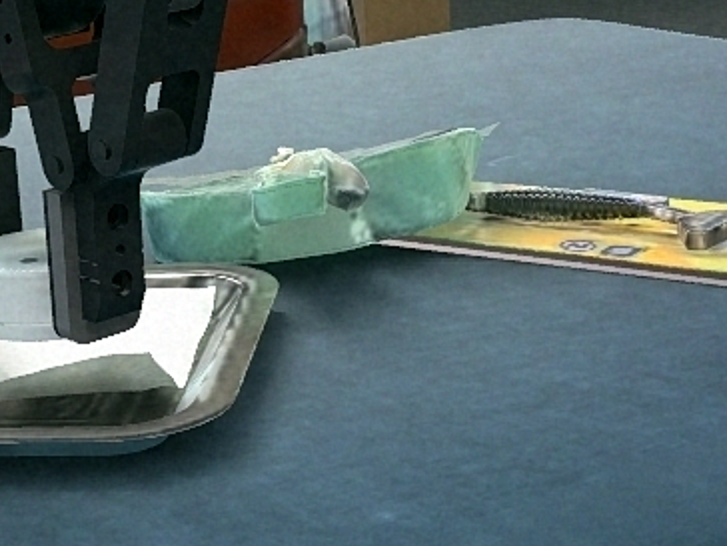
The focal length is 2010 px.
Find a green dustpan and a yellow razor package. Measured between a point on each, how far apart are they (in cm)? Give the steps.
Green dustpan: pixel (424, 191), depth ≈ 78.0 cm
Yellow razor package: pixel (546, 219), depth ≈ 81.3 cm
Difference in the image plane ≈ 5.4 cm
Depth difference = 81.3 − 78.0 = 3.3 cm
Straight-line distance = √(difference in the image plane² + depth difference²) = √(5.4² + 3.3²) = 6.3 cm
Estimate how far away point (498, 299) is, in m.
0.739
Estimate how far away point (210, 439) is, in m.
0.619
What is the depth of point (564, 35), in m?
1.281
